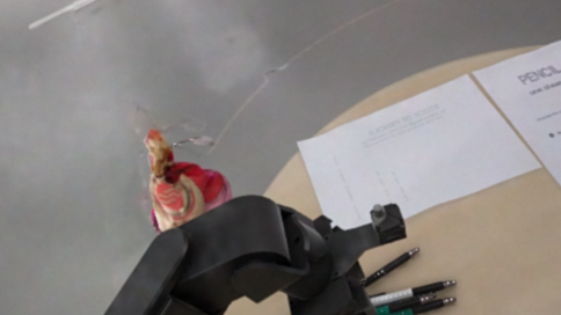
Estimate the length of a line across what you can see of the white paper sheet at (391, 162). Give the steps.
Physical span: about 30.0 cm
Endpoints: (315, 192), (504, 120)
Apparent span = sqrt((504 - 315)^2 + (192 - 120)^2) = 202 px
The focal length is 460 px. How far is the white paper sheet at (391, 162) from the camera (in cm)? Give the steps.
Depth = focal length * physical span / apparent span = 460 * 30.0 / 202 = 68.3 cm
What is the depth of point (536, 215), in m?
0.576
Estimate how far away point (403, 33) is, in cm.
204.0
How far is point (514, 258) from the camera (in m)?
0.553
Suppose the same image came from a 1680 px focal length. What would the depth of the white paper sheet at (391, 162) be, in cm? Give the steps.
Depth = focal length * physical span / apparent span = 1680 * 30.0 / 202 = 249.5 cm
